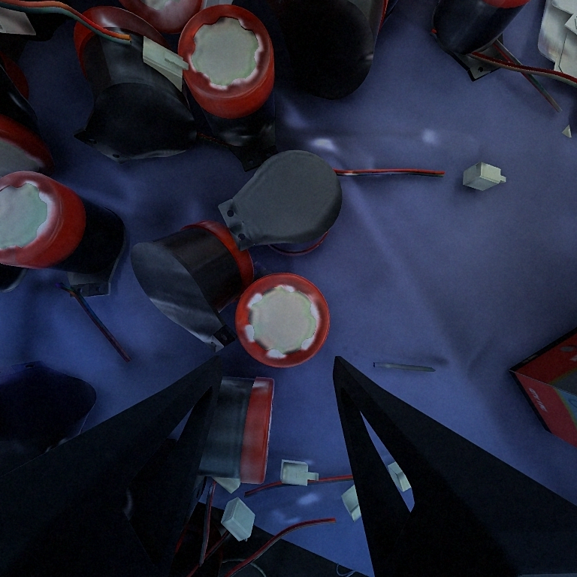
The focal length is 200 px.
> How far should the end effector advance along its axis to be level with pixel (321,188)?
3.7 cm.
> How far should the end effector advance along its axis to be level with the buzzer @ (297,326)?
0.9 cm.
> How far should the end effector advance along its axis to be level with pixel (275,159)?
4.3 cm.
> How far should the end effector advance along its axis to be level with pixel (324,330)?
0.8 cm.
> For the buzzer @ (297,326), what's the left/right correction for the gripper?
Right 1.0 cm.
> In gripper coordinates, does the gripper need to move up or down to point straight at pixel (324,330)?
Up.
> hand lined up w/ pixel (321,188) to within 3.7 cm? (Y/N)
N.
